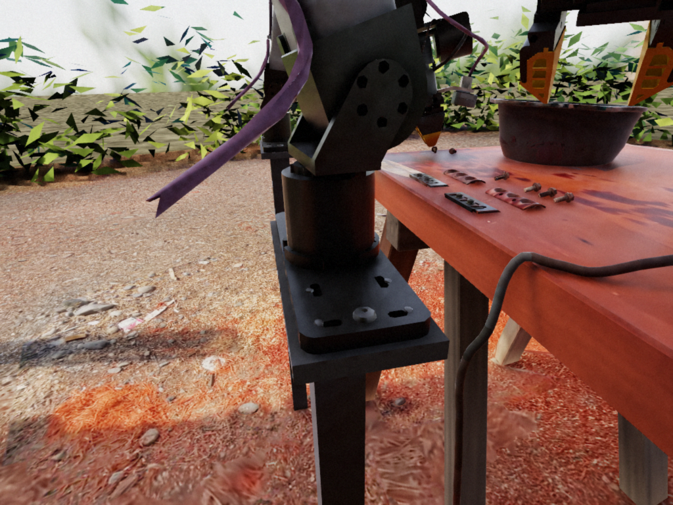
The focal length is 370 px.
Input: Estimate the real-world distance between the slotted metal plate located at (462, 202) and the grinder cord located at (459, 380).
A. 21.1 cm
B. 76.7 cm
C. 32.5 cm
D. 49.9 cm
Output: A. 21.1 cm
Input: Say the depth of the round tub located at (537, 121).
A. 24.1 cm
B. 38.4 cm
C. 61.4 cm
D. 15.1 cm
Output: C. 61.4 cm
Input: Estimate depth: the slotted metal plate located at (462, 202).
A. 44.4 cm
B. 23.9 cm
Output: A. 44.4 cm
